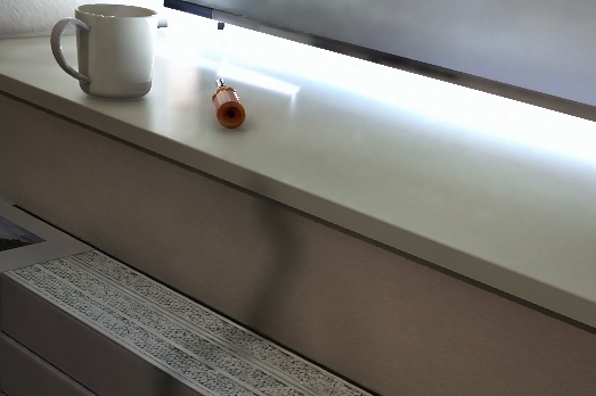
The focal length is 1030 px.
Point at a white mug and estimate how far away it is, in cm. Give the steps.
Location: (116, 44)
Edges: (51, 45), (153, 55)
Size in the image = √((153 − 51)² + (55 − 45)²) = 102 px
True size ≈ 11.4 cm
Distance from the camera = focal length × true size / size in the image = 1030 × 11.4 / 102 = 115.1 cm
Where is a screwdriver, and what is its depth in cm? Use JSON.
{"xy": [226, 109], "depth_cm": 109.3}
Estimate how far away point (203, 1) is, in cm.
157.3
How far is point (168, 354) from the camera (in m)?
0.960
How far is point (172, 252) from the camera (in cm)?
110.2
